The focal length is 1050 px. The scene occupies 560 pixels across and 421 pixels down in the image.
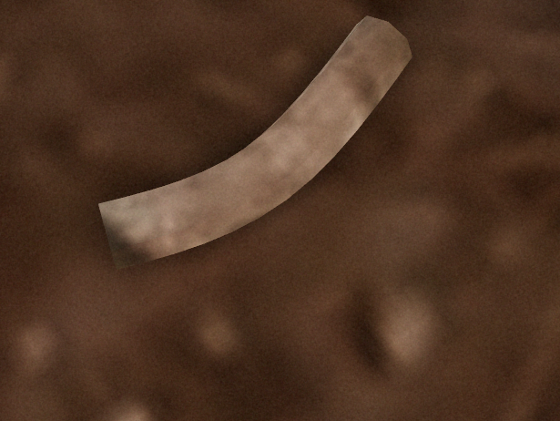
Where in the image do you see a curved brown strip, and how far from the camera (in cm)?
(241, 182), 20.3 cm

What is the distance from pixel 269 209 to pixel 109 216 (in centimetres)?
3.1

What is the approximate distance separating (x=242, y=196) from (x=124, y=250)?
0.025 meters

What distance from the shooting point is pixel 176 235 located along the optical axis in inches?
7.91

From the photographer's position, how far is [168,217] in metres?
0.200

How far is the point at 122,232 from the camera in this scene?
19.9 centimetres

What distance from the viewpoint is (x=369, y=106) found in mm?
216

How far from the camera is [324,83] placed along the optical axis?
21.3 centimetres

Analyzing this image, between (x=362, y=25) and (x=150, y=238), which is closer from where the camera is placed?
(x=150, y=238)

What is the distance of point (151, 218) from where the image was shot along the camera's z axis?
200 millimetres

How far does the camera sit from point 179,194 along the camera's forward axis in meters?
0.202

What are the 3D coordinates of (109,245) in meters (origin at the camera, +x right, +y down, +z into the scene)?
(-0.032, 0.007, 0.199)

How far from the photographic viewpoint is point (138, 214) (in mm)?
200

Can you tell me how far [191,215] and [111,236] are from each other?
0.050ft

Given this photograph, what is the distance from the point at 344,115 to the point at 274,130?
1.5 centimetres

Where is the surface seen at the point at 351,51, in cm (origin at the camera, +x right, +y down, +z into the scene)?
(1.5, -3.3, 21.6)
